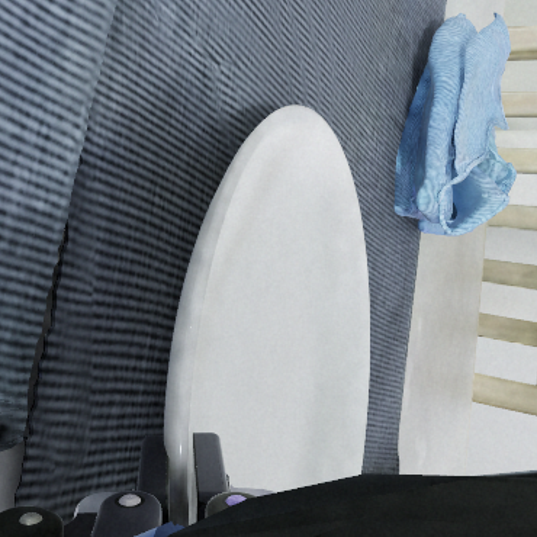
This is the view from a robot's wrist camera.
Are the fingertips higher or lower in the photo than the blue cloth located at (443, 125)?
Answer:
lower
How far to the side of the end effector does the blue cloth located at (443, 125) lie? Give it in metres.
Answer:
0.144 to the right
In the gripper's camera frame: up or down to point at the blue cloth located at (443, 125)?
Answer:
up
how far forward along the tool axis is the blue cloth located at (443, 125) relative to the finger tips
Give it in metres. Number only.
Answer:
0.213
